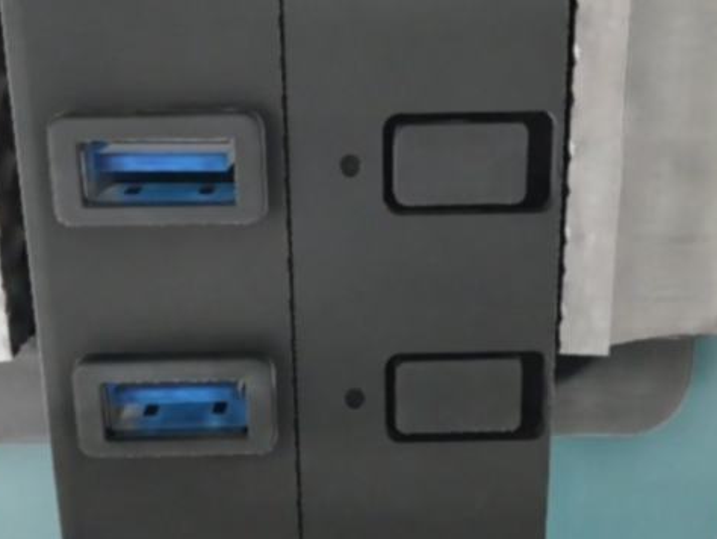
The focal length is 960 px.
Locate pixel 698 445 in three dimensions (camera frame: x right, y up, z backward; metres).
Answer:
(0.053, -0.027, -0.149)

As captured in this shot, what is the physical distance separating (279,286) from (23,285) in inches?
1.02

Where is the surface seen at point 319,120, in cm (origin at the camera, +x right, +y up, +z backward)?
(-0.3, 1.2, -7.9)

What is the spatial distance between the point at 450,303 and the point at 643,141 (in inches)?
0.83

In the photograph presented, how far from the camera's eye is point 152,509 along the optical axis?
8.8 cm

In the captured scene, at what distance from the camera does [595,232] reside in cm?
8.3

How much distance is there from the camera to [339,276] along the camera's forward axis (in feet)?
0.271

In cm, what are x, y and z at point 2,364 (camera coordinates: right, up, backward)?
(-5.0, -1.3, -13.6)

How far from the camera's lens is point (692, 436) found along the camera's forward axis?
0.489 ft

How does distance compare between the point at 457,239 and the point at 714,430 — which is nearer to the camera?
the point at 457,239

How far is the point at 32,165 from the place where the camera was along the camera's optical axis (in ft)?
0.262

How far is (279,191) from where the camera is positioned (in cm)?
8.1

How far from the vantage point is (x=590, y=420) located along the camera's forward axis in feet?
0.450

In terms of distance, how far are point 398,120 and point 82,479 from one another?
0.043 meters

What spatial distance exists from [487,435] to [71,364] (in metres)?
0.038

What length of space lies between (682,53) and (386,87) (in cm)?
2.4

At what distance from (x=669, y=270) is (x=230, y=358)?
39 millimetres

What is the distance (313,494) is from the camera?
88 millimetres

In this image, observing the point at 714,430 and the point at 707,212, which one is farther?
the point at 714,430

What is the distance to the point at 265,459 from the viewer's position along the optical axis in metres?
0.087
